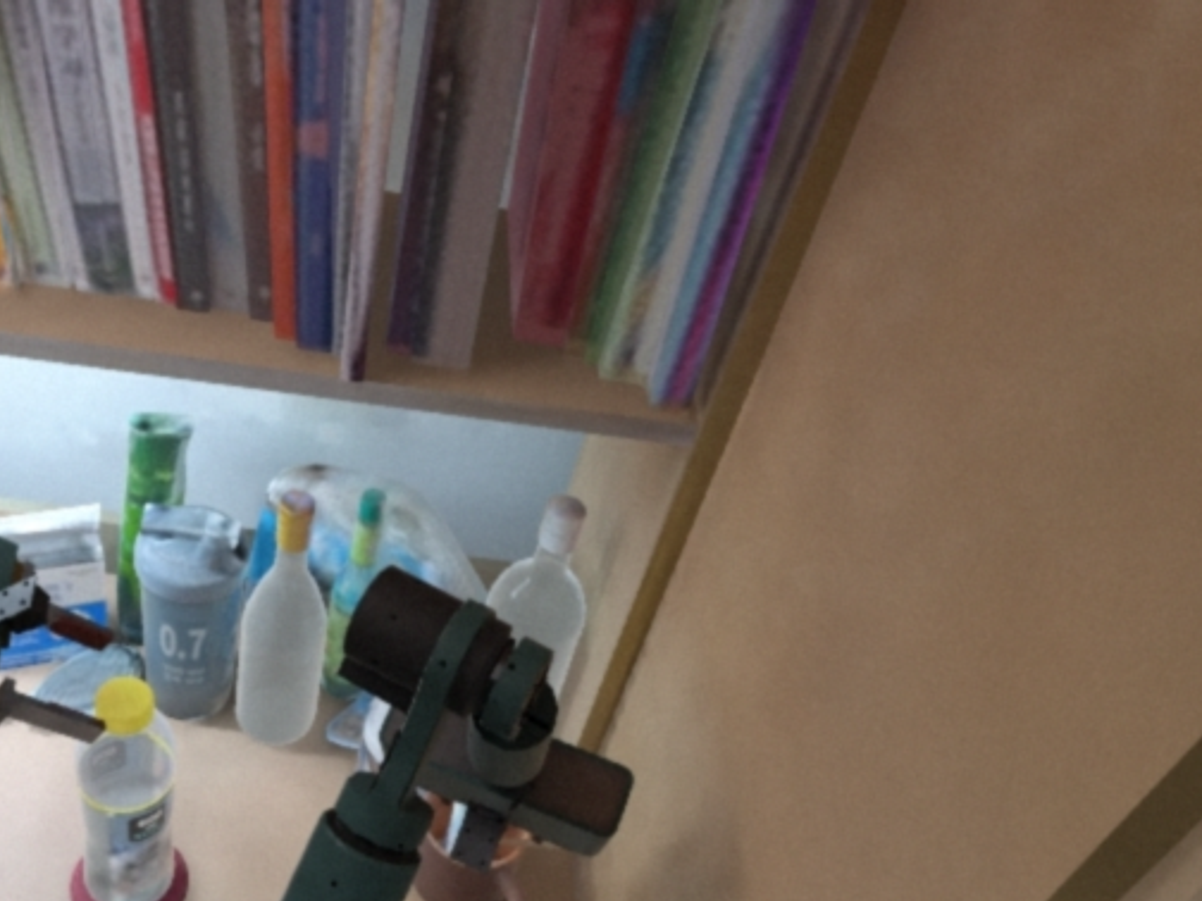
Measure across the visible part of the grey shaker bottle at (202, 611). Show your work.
Physical size ≈ 8.1 cm
Edges: (143, 611), (240, 611)
Size in the image = 240 − 143 = 97 px
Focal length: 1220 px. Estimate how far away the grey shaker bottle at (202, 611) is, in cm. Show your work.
Depth = focal length × physical size ÷ size in the image = 1220 × 8.1 ÷ 97 = 101.9 cm
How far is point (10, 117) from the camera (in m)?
0.711
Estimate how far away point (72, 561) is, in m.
1.067
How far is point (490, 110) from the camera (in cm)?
67.1
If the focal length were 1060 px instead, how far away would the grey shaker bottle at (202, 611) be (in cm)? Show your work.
Depth = focal length × physical size ÷ size in the image = 1060 × 8.1 ÷ 97 = 88.5 cm
